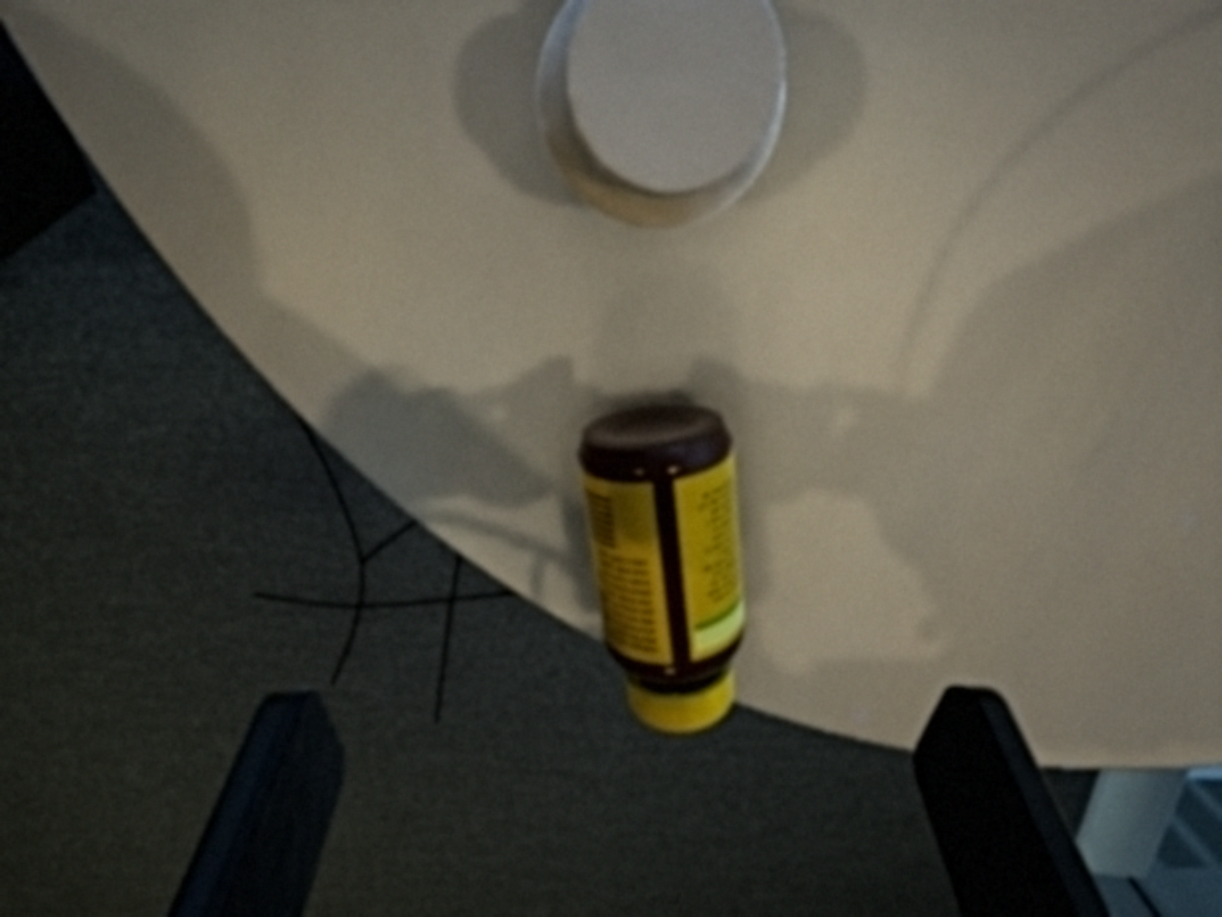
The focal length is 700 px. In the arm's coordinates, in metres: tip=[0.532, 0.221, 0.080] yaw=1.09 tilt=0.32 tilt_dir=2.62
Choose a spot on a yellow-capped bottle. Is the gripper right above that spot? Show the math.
Yellow-capped bottle: pixel (662, 532)
Where the gripper would land: (613, 399)
Offset right in the picture ~ 0.014 m
Offset up in the picture ~ -0.027 m
Picture right, in the arm's axes = (cos(yaw), sin(yaw)) = (cos(1.09), sin(1.09)) = (0.462, 0.887)
Picture up, in the arm's axes = (-sin(yaw), cos(yaw)) = (-0.887, 0.462)
Move = offset right * picture right + offset up * picture up = 0.014 * (0.462, 0.887) + (-0.027) * (-0.887, 0.462) = (0.030, 0.000) m
Target = tip + move = (0.532, 0.221) + (0.030, 0.000) = (0.562, 0.221) m
Length of the move = sqrt(0.030**2 + 0.000**2) = 0.030 m
Lined up (within 0.02 m)? 0.030 >= 0.02, so no
